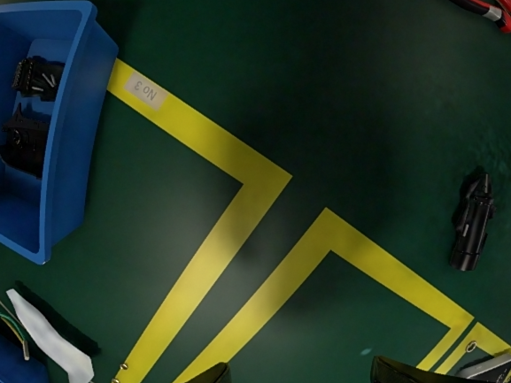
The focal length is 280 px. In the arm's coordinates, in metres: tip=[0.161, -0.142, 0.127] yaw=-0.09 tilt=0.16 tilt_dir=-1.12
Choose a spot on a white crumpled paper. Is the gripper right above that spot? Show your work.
White crumpled paper: at (72, 360)
Going straight down, the gripper lands at: (287, 299)
Gap right in the picture: about -0.175 m
Gap up in the picture: about -0.062 m
Picture right, in the arm's axes = (cos(yaw), sin(yaw)) = (cos(-0.09), sin(-0.09)) = (0.996, -0.090)
Picture up, in the arm's axes = (-sin(yaw), cos(yaw)) = (0.090, 0.996)
Move = gap right * picture right + gap up * picture up = -0.175 * (0.996, -0.090) + (-0.062) * (0.090, 0.996) = (-0.180, -0.046) m
Goal = tip + move = (0.161, -0.142) + (-0.180, -0.046) = (-0.019, -0.188) m
Length of the move = sqrt((-0.180)^2 + (-0.046)^2) = 0.186 m
Lined up (within 0.02 m)? 0.186 >= 0.02, so no
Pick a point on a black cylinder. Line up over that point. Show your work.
Black cylinder: at (477, 195)
Going straight down, the gripper lands at: (287, 299)
Gap right in the picture: about 0.136 m
Gap up in the picture: about 0.071 m
Picture right, in the arm's axes = (cos(yaw), sin(yaw)) = (cos(-0.09), sin(-0.09)) = (0.996, -0.090)
Picture up, in the arm's axes = (-sin(yaw), cos(yaw)) = (0.090, 0.996)
Move = gap right * picture right + gap up * picture up = 0.136 * (0.996, -0.090) + 0.071 * (0.090, 0.996) = (0.142, 0.058) m
Goal = tip + move = (0.161, -0.142) + (0.142, 0.058) = (0.303, -0.084) m
Length of the move = sqrt(0.142^2 + 0.058^2) = 0.153 m
Lined up before moving (within 0.02 m)? 0.153 >= 0.02, so no
